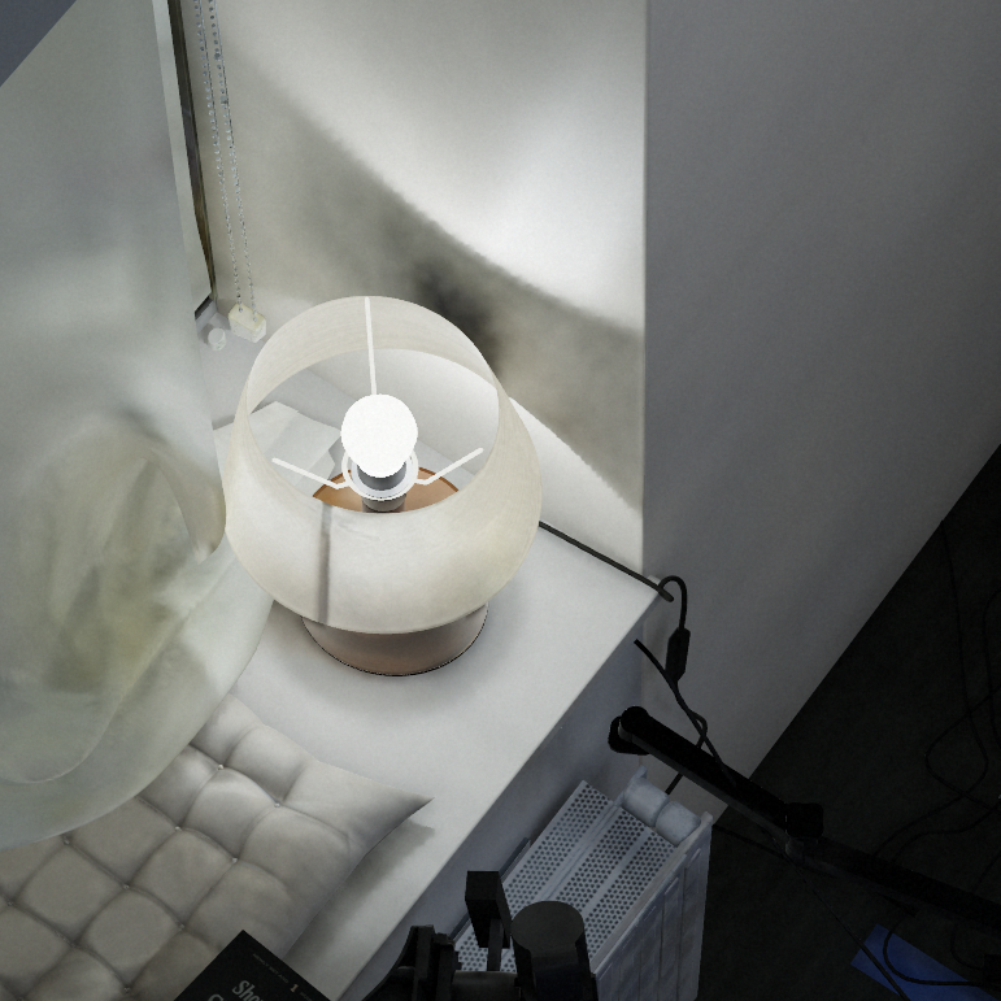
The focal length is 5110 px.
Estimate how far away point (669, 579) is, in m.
4.339
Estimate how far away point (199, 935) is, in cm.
415.6
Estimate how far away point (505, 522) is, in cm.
408.2
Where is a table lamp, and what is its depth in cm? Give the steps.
Pixel: (421, 591)
Edges: (257, 357), (497, 593)
Span in the image = sqrt((497 - 257)**2 + (593 - 357)**2) = 337 px
Actual span ~ 27.2 cm
Distance = focal length * actual span / span in the image = 5110 * 27.2 / 337 = 412.4 cm
